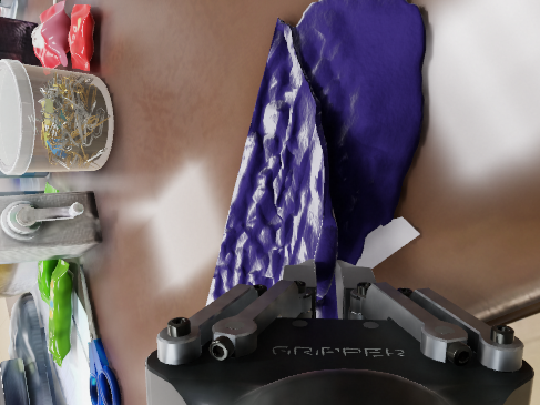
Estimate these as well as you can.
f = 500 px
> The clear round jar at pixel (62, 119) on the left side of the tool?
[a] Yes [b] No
a
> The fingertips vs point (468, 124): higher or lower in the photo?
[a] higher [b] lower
b
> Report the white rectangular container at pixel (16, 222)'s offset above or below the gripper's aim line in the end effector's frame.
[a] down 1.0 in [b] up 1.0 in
a
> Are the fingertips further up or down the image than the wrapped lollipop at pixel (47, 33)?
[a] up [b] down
b
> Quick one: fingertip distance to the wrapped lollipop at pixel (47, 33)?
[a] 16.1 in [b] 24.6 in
a
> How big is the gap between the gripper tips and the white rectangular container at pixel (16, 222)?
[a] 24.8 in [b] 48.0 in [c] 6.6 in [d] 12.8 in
d
